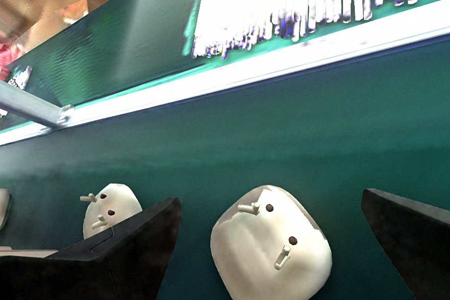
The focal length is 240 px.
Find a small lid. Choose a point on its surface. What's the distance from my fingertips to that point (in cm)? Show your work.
Where the fingertips would meet: pixel (271, 204), depth ≈ 11.2 cm
Small lid: pixel (280, 272), depth ≈ 17.5 cm
Ahead = object depth - fingertip depth = 17.5 - 11.2 = 6.3 cm
Right of the fingertips ≈ 1.4 cm
Down from the fingertips ≈ 5.8 cm
Distance = √(ahead² + right² + down²) = √(6.3² + 1.4² + 5.8²) = 8.7 cm
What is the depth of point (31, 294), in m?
0.04
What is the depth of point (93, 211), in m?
0.31
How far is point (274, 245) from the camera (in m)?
0.18
